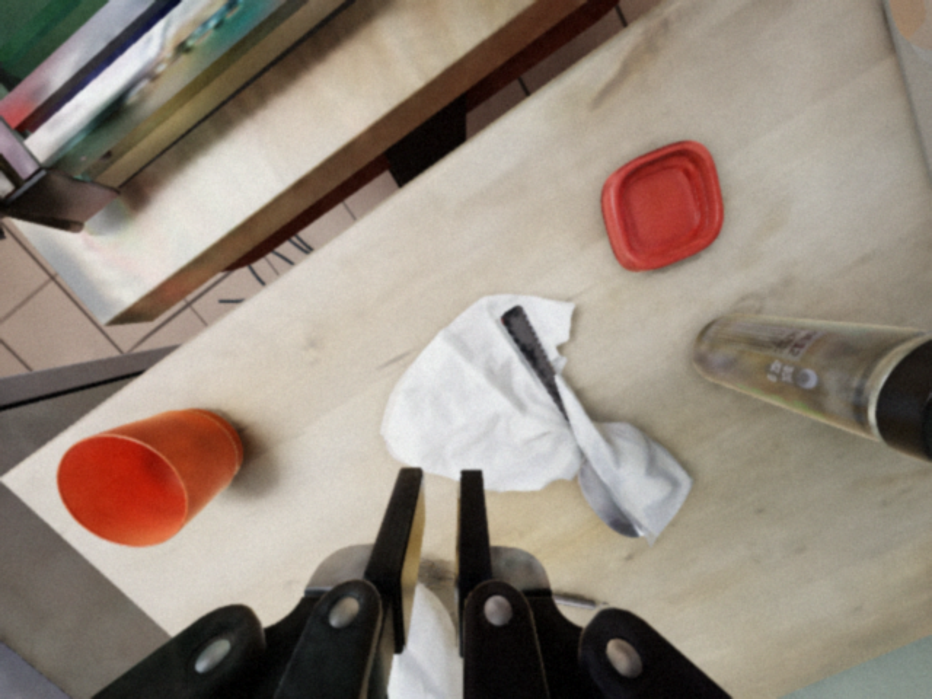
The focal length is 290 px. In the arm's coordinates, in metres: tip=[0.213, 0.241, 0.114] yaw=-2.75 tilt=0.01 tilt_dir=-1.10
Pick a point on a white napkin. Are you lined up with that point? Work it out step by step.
White napkin: at (453, 405)
Spot straight below the gripper: (454, 389)
Gap right in the picture ≈ 0.000 m
Gap up in the picture ≈ -0.011 m
Picture right, in the arm's axes = (cos(yaw), sin(yaw)) = (cos(-2.75), sin(-2.75)) = (-0.924, -0.382)
Picture up, in the arm's axes = (-sin(yaw), cos(yaw)) = (0.382, -0.924)
Move = gap right × picture right + gap up × picture up = 0.000 × (-0.924, -0.382) + (-0.011) × (0.382, -0.924) = (-0.004, 0.010) m
Goal = tip + move = (0.213, 0.241) + (-0.004, 0.010) = (0.209, 0.251) m
Distance to move = √((-0.004)² + 0.010²) = 0.011 m
Lined up (within 0.02 m)? 0.011 < 0.02, so yes
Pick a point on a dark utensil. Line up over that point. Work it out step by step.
Dark utensil: at (542, 367)
Spot straight below the gripper: (454, 389)
Gap right in the picture ≈ 0.059 m
Gap up in the picture ≈ 0.015 m
Picture right, in the arm's axes = (cos(yaw), sin(yaw)) = (cos(-2.75), sin(-2.75)) = (-0.924, -0.382)
Picture up, in the arm's axes = (-sin(yaw), cos(yaw)) = (0.382, -0.924)
Move = gap right × picture right + gap up × picture up = 0.059 × (-0.924, -0.382) + 0.015 × (0.382, -0.924) = (-0.049, -0.036) m
Goal = tip + move = (0.213, 0.241) + (-0.049, -0.036) = (0.164, 0.205) m
Distance to move = √((-0.049)² + (-0.036)²) = 0.061 m
Lined up to begin with (within 0.02 m)? 0.061 ≥ 0.02, so no
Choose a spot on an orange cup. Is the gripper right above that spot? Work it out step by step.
Orange cup: at (137, 506)
Spot straight below the gripper: (454, 389)
Gap right in the picture ≈ -0.210 m
Gap up in the picture ≈ -0.074 m
Picture right, in the arm's axes = (cos(yaw), sin(yaw)) = (cos(-2.75), sin(-2.75)) = (-0.924, -0.382)
Picture up, in the arm's axes = (-sin(yaw), cos(yaw)) = (0.382, -0.924)
Move = gap right × picture right + gap up × picture up = -0.210 × (-0.924, -0.382) + (-0.074) × (0.382, -0.924) = (0.166, 0.149) m
Goal = tip + move = (0.213, 0.241) + (0.166, 0.149) = (0.379, 0.390) m
Distance to move = √(0.166² + 0.149²) = 0.223 m
Lined up (within 0.02 m)? 0.223 ≥ 0.02, so no
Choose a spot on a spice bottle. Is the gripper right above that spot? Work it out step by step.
Spice bottle: at (822, 361)
Spot straight below the gripper: (454, 389)
Gap right in the picture ≈ 0.163 m
Gap up in the picture ≈ 0.036 m
Picture right, in the arm's axes = (cos(yaw), sin(yaw)) = (cos(-2.75), sin(-2.75)) = (-0.924, -0.382)
Picture up, in the arm's axes = (-sin(yaw), cos(yaw)) = (0.382, -0.924)
Move = gap right × picture right + gap up × picture up = 0.163 × (-0.924, -0.382) + 0.036 × (0.382, -0.924) = (-0.137, -0.096) m
Goal = tip + move = (0.213, 0.241) + (-0.137, -0.096) = (0.076, 0.145) m
Distance to move = √((-0.137)² + (-0.096)²) = 0.167 m
Lined up (within 0.02 m)? 0.167 ≥ 0.02, so no
